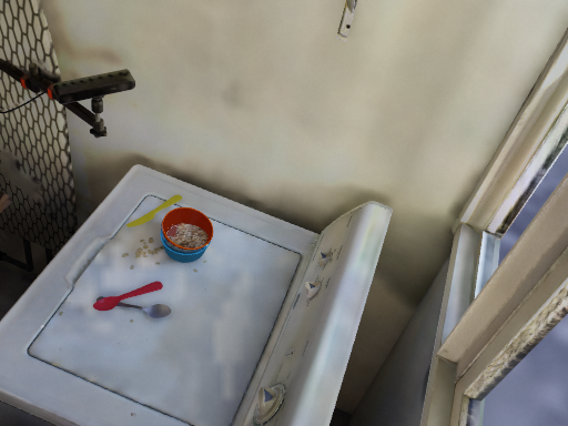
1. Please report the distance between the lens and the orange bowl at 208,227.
4.5 ft
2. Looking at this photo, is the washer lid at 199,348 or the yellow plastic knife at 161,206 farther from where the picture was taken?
the yellow plastic knife
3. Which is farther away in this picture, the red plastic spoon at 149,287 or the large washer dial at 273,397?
the red plastic spoon
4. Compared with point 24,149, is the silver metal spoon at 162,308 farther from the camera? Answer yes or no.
no
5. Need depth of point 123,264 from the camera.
4.3 ft
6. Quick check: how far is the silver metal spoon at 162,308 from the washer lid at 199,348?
0.4 ft
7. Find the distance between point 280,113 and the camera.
4.5 ft
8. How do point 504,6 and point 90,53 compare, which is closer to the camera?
point 504,6
